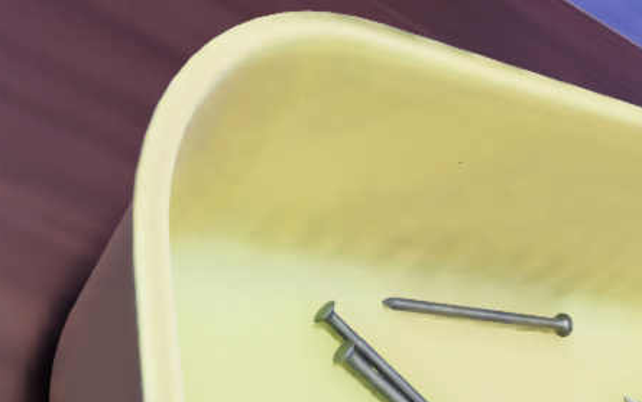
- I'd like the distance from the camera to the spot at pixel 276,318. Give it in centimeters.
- Approx. 19.0 cm
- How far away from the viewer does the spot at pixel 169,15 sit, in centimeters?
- Approx. 22.3 cm
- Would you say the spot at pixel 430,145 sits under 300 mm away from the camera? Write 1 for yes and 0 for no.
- 1
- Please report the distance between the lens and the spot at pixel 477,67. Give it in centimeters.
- Approx. 16.3 cm
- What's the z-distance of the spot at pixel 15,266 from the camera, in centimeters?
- Approx. 16.2 cm
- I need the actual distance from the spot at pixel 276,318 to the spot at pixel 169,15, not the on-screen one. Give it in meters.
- Approx. 0.086 m
